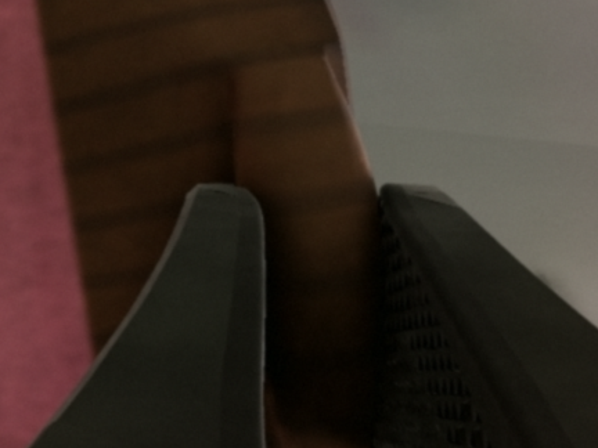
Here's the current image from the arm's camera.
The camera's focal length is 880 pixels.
Is the spot at pixel <425, 44> more in the foreground than the spot at pixel <381, 315>?

No

From where this photo was taken, how far away is the spot at pixel <173, 50> in centimetres?

Around 10 cm

What's the depth of the spot at pixel <237, 0> in this frame in centimetres?

Around 10 cm

i need the depth for the spot at pixel <343, 404>
Report lengths in centimetres.

Around 8 cm

Tell me whether the spot at pixel <179, 26> is closer to the camera than the spot at pixel <541, 255>.

Yes

